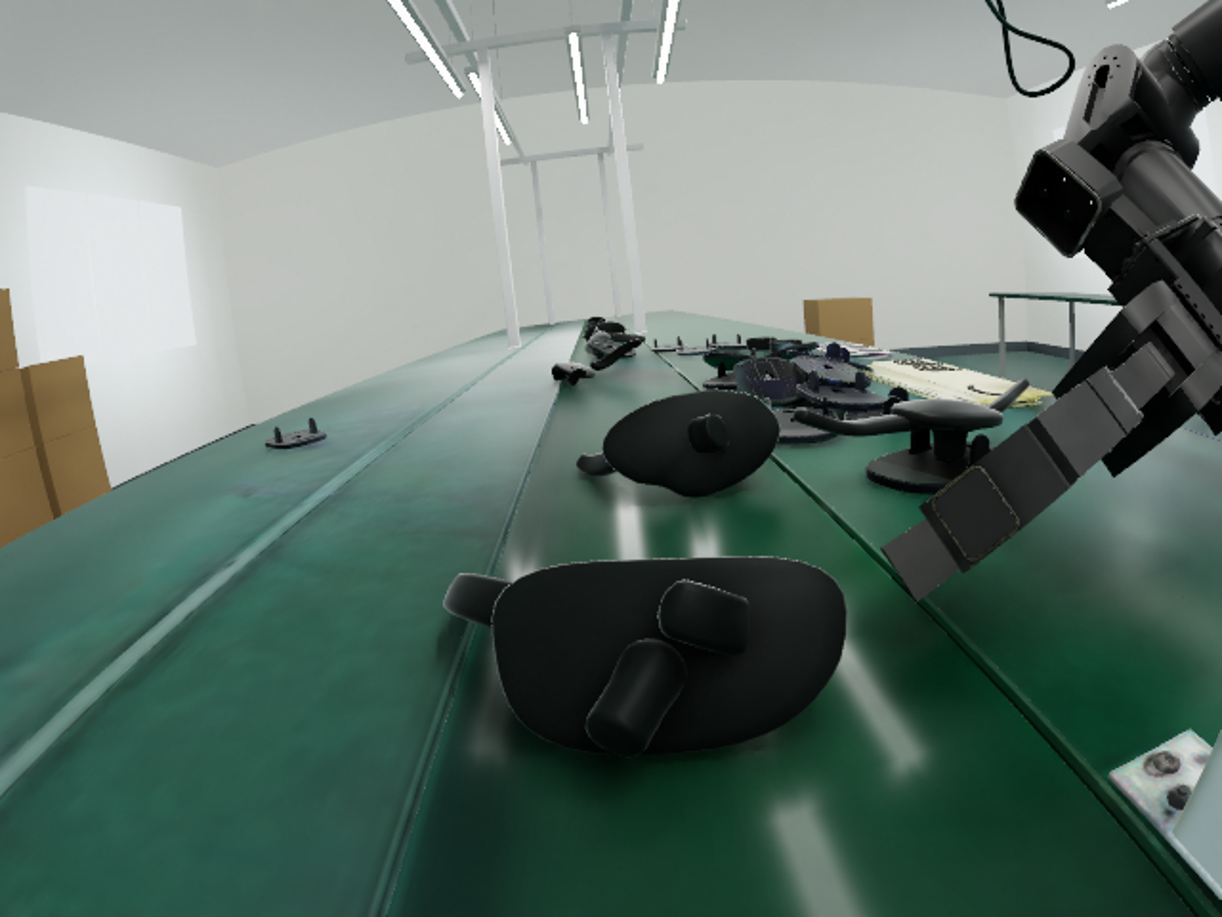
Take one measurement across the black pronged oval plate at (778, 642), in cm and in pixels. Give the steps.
Physical span ≈ 6.7 cm
Opposite edges: (643, 559), (650, 754)
Span in pixels = √((650 - 643)² + (754 - 559)²) = 195 px
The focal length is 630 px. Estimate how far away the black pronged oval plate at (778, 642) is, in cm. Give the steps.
Distance from the camera = focal length × physical span / span in pixels = 630 × 6.7 / 195 = 21.6 cm
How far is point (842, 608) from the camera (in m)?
0.202
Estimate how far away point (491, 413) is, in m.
0.893
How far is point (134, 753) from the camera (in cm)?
19.0
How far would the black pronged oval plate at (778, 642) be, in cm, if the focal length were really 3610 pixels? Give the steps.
Distance from the camera = focal length × physical span / span in pixels = 3610 × 6.7 / 195 = 124.0 cm
